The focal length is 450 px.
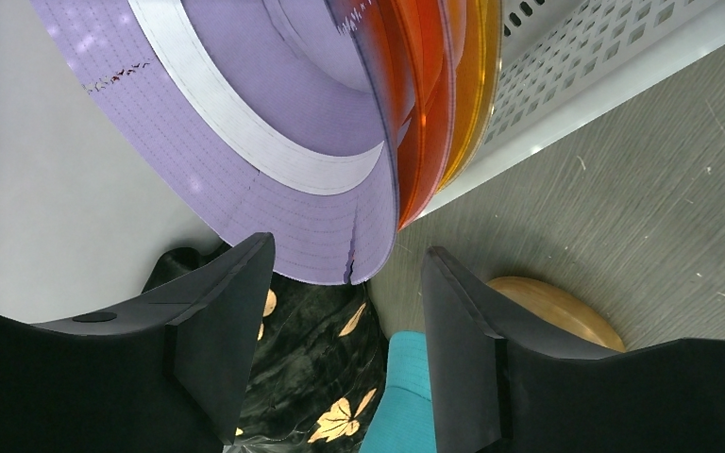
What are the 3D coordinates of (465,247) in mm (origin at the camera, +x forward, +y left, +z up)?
(464, -107, -22)

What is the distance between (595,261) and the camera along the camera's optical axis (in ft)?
1.20

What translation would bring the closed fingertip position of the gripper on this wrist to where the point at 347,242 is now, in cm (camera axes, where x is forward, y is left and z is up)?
(6.4, 0.3, -0.5)

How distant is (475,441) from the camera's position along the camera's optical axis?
0.286 ft

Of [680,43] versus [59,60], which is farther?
[59,60]

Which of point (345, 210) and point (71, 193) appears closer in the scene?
point (345, 210)

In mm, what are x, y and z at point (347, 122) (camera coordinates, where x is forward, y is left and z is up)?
(281, 9, 65)

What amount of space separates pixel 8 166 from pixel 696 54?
1.409 ft

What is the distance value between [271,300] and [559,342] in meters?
0.50

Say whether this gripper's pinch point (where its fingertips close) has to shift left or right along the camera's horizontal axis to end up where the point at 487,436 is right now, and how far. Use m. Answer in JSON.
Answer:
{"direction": "right", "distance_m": 0.026}

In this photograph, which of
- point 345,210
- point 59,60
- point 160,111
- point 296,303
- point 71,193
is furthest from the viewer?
point 296,303

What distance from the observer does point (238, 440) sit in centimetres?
58.5

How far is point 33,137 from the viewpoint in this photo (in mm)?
348

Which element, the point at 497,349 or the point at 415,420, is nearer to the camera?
the point at 497,349

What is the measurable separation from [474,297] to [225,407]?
0.213ft

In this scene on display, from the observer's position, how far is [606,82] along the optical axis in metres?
0.17

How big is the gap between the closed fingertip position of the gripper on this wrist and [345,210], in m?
0.08

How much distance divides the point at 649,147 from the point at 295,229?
22.3 cm

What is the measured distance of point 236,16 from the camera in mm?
287

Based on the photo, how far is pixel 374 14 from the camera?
0.422 ft

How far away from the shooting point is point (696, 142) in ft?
0.85

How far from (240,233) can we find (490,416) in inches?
8.77

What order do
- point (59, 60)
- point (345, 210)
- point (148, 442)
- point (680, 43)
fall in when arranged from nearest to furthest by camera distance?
point (148, 442) < point (680, 43) < point (345, 210) < point (59, 60)

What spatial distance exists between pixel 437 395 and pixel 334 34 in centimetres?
23.2

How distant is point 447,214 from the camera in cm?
44.8

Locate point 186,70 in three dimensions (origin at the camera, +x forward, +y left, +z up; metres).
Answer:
(0.279, 0.110, 0.098)

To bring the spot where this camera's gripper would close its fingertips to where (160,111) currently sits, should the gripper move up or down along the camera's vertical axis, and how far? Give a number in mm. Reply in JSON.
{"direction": "up", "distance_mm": 75}
